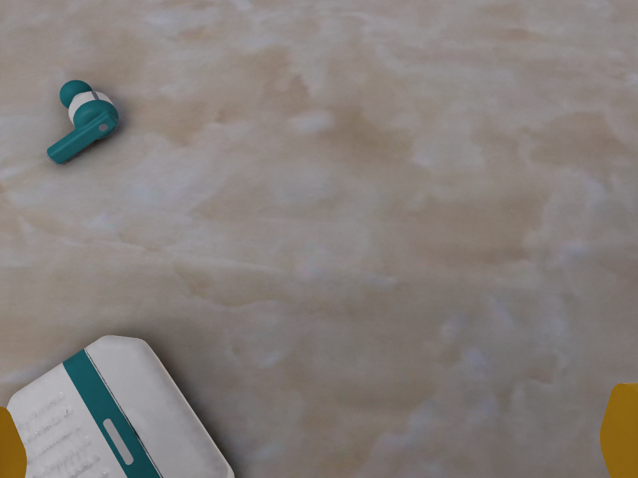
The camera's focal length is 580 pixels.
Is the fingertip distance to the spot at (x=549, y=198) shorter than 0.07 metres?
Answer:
No
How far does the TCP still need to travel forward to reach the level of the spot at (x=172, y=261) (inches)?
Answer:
About 4.2 inches.
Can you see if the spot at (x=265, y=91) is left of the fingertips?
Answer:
Yes
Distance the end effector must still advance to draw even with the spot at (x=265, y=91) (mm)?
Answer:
That'd be 174 millimetres.
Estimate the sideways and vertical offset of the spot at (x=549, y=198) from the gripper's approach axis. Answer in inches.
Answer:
Move 3.5 inches right and 0.9 inches down.
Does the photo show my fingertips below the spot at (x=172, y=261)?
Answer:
Yes.
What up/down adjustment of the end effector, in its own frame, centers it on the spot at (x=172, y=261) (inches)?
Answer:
Go 1.4 inches down.
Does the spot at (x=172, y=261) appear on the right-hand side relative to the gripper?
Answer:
No
